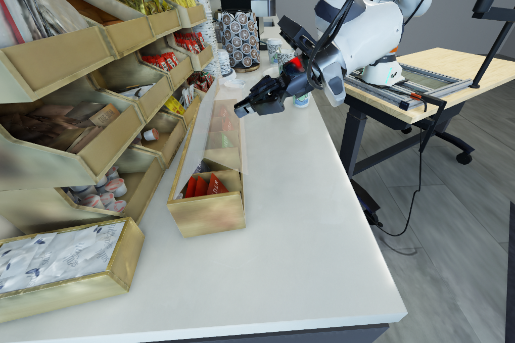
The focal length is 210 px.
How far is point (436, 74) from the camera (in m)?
1.142
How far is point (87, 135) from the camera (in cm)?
30.9
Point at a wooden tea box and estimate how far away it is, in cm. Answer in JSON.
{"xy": [219, 151], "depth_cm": 31.2}
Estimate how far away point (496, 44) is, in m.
0.937
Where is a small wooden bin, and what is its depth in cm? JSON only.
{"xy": [97, 283], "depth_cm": 27.4}
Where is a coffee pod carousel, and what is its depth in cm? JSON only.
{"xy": [248, 59], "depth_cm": 105.9}
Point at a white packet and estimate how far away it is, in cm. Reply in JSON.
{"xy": [82, 239], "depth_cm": 29.9}
